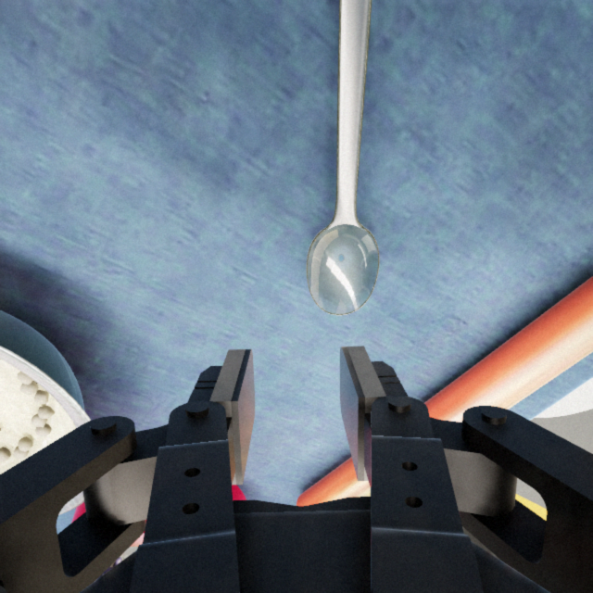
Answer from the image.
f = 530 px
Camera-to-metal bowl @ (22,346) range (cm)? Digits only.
20.5
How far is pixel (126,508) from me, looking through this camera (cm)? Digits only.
10.7
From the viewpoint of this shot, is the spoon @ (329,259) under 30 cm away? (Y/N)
Y
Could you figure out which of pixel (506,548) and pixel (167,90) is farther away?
pixel (167,90)
